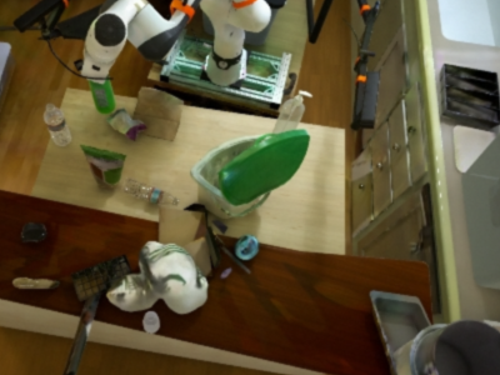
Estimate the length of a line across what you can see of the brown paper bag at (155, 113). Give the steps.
Real size ≈ 17.0 cm
Edges: (135, 108), (179, 119)
Size in the image = √((179 - 135)² + (119 - 108)²) = 45 px
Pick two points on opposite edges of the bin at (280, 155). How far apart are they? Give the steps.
Real size ≈ 21.8 cm
Edges: (236, 137), (268, 195)
Size in the image = √((268 - 236)² + (195 - 137)²) = 66 px
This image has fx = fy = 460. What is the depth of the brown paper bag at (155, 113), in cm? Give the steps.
Distance = focal length · real size / size in the image = 460 · 17.0 / 45 = 173.8 cm
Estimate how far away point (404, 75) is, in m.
2.073
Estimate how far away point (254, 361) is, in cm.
189.7
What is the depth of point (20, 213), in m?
1.339
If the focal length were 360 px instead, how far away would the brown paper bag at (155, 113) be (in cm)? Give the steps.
Distance = focal length · real size / size in the image = 360 · 17.0 / 45 = 136.0 cm
